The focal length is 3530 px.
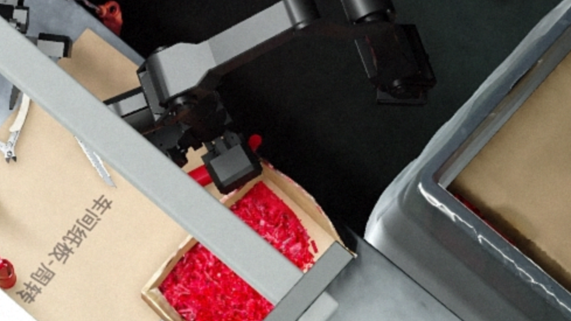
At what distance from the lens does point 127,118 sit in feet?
14.15

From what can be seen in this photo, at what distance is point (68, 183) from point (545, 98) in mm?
675

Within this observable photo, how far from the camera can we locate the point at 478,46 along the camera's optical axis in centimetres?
545.2

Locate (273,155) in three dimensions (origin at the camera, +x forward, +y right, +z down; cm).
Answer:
(539.8, -1.8, -0.7)

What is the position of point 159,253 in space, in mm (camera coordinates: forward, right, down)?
(4526, -162, 120)

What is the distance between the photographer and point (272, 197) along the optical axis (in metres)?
4.54

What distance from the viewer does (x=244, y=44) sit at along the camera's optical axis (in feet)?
13.81

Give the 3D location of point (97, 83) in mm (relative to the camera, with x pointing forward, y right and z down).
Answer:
(4595, -245, -100)

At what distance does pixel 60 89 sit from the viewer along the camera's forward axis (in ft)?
11.70

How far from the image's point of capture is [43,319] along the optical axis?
14.763 feet

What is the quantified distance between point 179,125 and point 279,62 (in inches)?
42.87

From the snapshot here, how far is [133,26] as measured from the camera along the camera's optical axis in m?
5.46

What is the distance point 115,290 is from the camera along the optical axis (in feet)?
14.80

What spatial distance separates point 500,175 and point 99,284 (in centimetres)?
58.5

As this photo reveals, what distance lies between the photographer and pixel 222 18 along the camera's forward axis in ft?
17.93
